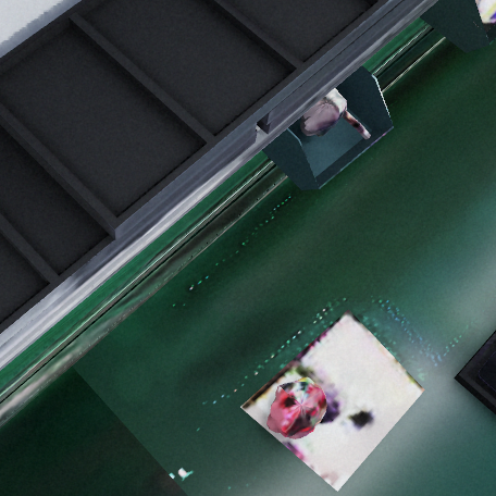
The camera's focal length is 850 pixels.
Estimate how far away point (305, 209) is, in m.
1.303
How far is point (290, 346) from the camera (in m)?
1.207
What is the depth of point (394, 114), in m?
1.381
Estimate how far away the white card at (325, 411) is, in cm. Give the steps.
True size: about 20.2 cm
Edges: (288, 449), (387, 350)
Size in the image = sqrt((387 - 288)^2 + (449 - 350)^2) = 140 px
Depth = focal length * true size / size in the image = 850 * 20.2 / 140 = 122.6 cm
